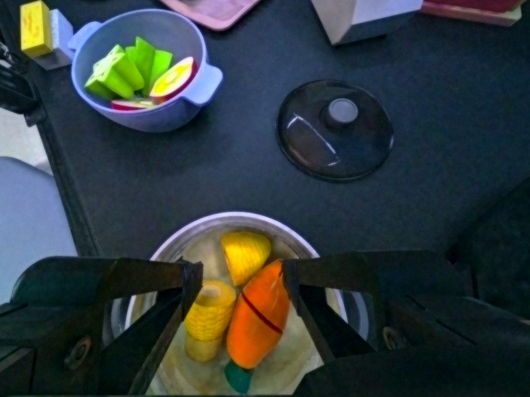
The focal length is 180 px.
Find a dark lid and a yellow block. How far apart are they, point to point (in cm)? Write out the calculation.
Dark lid: at (323, 123), depth ~ 17.7 cm
Yellow block: at (31, 32), depth ~ 20.3 cm
Offset across the image ~ 34.1 cm
Depth offset = 20.3 - 17.7 = 2.6 cm
Total distance = sqrt(offset across the image**2 + depth offset**2) = sqrt(34.1**2 + 2.6**2) = 34.2 cm
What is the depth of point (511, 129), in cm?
18.3
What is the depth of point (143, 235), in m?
0.167
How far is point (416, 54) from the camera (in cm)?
21.4
